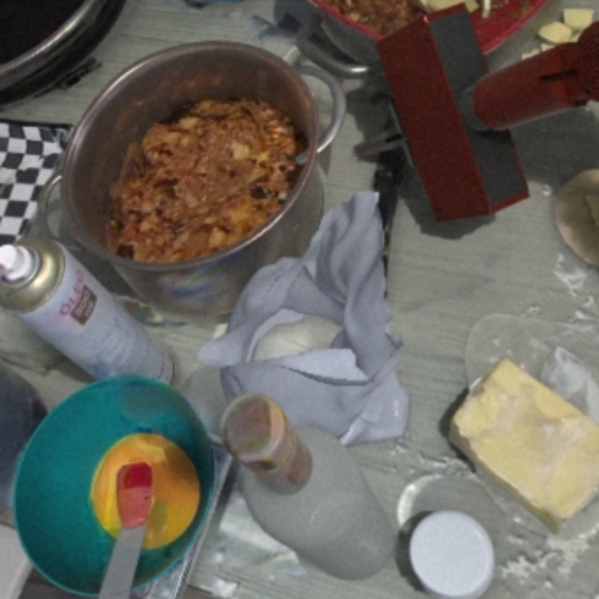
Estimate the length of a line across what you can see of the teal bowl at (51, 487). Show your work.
Real span ≈ 16.7 cm
Opposite edges: (33, 567), (193, 407)
Span in pixels = sqrt((193 - 33)^2 + (567 - 407)^2) = 226 px
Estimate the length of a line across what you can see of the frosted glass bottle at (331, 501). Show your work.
Real span ≈ 6.0 cm
Opposite edges: (283, 544), (363, 473)
Span in pixels = sqrt((363 - 283)^2 + (544 - 473)^2) = 107 px
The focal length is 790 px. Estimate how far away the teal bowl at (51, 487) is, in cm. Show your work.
Distance = focal length * real span / span in pixels = 790 * 16.7 / 226 = 58.4 cm
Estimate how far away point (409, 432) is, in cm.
65.9
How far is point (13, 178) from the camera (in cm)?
89.0
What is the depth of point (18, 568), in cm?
110.5
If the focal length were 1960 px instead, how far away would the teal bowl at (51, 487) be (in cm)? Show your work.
Distance = focal length * real span / span in pixels = 1960 * 16.7 / 226 = 144.8 cm
